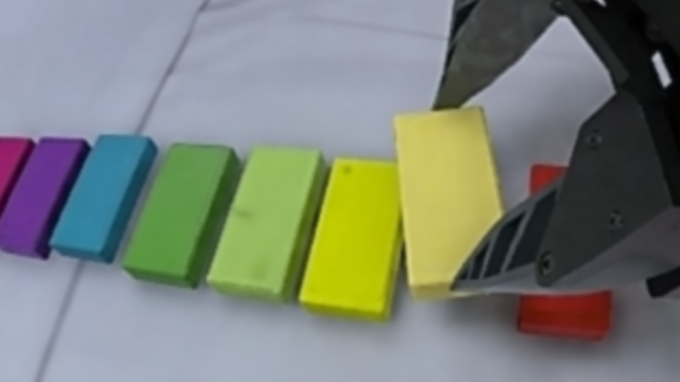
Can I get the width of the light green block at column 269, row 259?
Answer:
about 0.032 m
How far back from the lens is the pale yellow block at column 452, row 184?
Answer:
about 0.174 m
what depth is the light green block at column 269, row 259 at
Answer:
about 0.209 m
